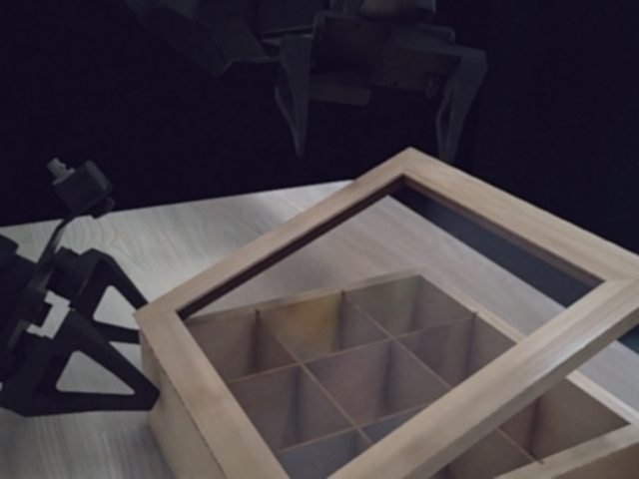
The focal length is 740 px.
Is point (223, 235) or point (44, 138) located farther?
point (44, 138)

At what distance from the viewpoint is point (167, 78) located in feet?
5.650

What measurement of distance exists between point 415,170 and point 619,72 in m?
1.320

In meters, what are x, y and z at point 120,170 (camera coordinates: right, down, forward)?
(-0.486, -0.169, 1.799)

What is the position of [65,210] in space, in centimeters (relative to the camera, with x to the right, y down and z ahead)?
(-62.4, -7.2, 181.1)

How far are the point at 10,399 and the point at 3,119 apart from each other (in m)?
1.455

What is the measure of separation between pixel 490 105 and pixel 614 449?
149.3 centimetres

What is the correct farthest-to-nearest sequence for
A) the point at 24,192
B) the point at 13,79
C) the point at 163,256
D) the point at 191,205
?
the point at 24,192 > the point at 13,79 > the point at 191,205 > the point at 163,256

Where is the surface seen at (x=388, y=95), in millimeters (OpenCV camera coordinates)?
(177, -368, 1879)

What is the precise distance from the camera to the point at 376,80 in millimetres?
581

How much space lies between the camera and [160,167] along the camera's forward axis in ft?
5.933

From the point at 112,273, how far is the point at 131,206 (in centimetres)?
133.4

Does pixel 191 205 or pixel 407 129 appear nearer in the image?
pixel 191 205

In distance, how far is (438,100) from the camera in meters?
1.943

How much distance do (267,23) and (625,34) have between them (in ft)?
3.853

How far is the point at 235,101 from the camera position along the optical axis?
1755 mm

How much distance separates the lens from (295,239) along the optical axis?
497 mm

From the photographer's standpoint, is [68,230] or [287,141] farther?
[287,141]

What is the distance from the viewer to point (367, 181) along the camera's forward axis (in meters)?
0.524

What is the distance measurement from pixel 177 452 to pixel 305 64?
0.881 feet

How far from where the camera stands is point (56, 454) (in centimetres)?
48.8

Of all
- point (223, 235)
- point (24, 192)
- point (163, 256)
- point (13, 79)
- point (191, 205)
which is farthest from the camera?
point (24, 192)

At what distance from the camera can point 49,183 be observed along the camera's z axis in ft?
5.851
